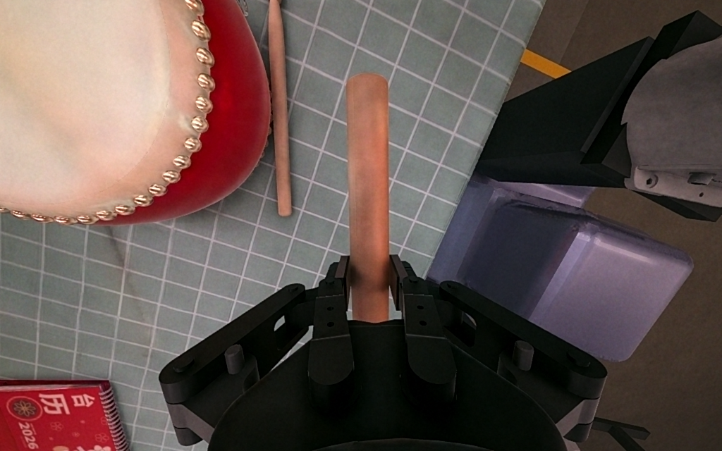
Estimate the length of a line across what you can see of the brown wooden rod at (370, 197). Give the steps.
True size ≈ 2.6 cm
Edge pixels: (348, 198), (389, 197)
Apparent size = sqrt((389 - 348)^2 + (198 - 197)^2) = 41 px
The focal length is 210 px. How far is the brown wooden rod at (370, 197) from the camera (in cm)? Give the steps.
Distance = focal length * true size / apparent size = 210 * 2.6 / 41 = 13.3 cm
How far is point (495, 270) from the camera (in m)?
0.39
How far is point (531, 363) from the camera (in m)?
0.07
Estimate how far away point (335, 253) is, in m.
0.29
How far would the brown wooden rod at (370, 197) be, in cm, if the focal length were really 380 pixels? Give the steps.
Distance = focal length * true size / apparent size = 380 * 2.6 / 41 = 24.1 cm
